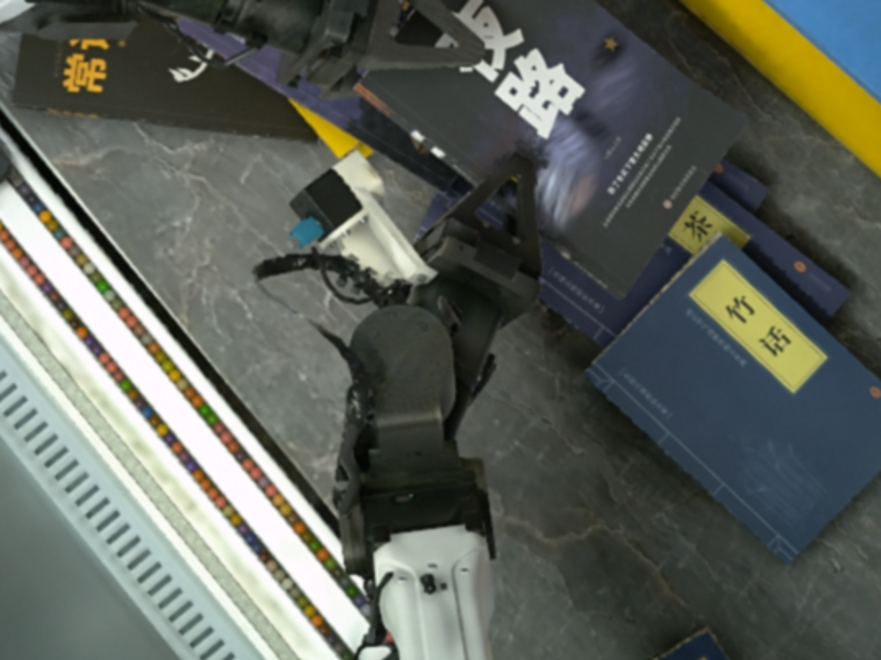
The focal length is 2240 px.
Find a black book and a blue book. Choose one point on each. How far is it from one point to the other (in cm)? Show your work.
Black book: pixel (578, 76), depth: about 139.7 cm
Blue book: pixel (790, 400), depth: about 146.1 cm
Difference across the image: about 25.0 cm
Depth difference = 146.1 - 139.7 = 6.4 cm
Straight-line distance = sqrt(difference across the image^2 + depth difference^2) = sqrt(25.0^2 + 6.4^2) = 25.8 cm
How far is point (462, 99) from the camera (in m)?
1.369
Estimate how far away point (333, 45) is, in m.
1.312
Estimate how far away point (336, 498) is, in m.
1.275
